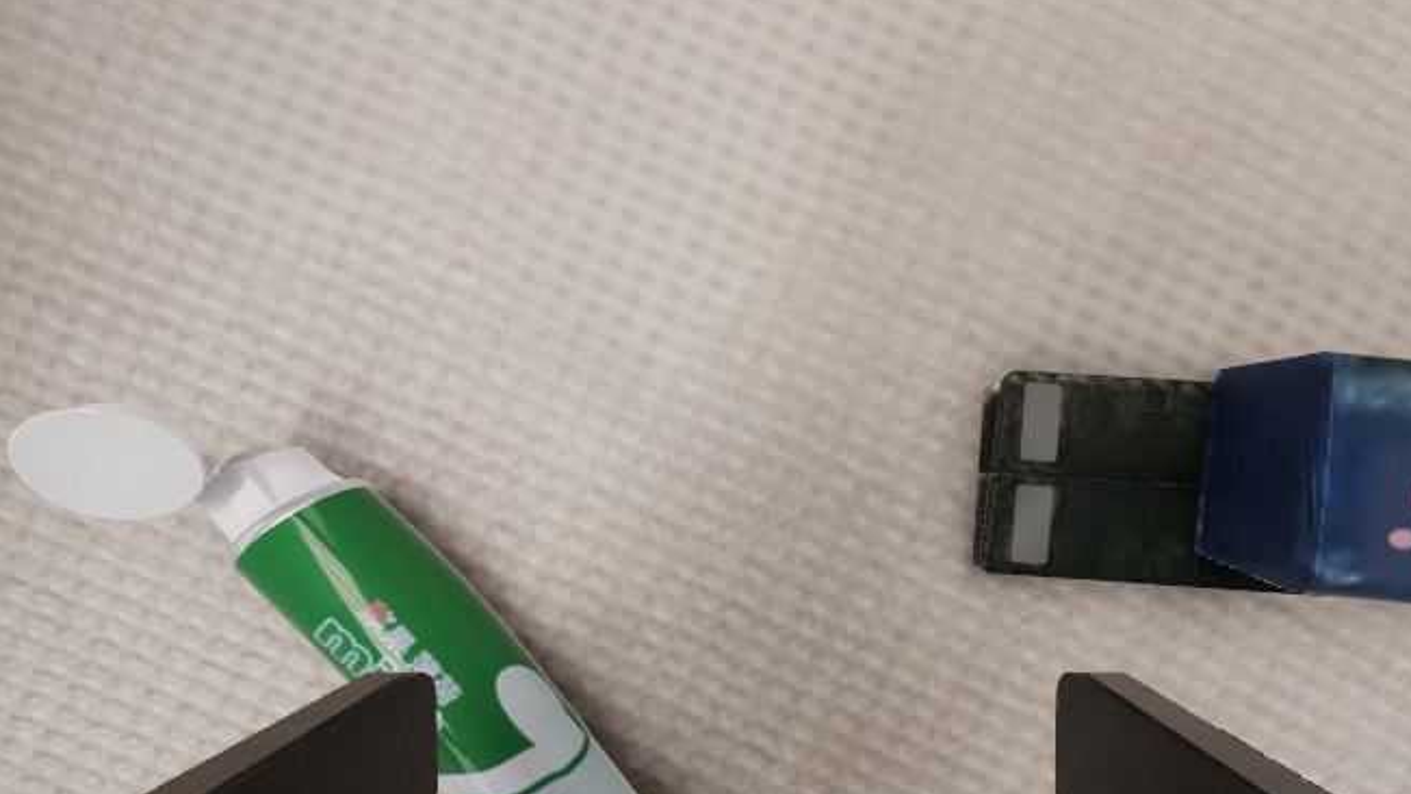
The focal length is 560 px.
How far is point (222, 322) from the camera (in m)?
0.184
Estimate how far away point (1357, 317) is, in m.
0.184
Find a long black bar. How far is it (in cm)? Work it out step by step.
Location: (1080, 469)
Opposite edges: (1137, 583), (1151, 377)
Apparent size = sqrt((1151 - 1137)^2 + (583 - 377)^2) = 206 px
Real size: about 6.2 cm
Depth = focal length * real size / apparent size = 560 * 6.2 / 206 = 16.9 cm
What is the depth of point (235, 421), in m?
0.185
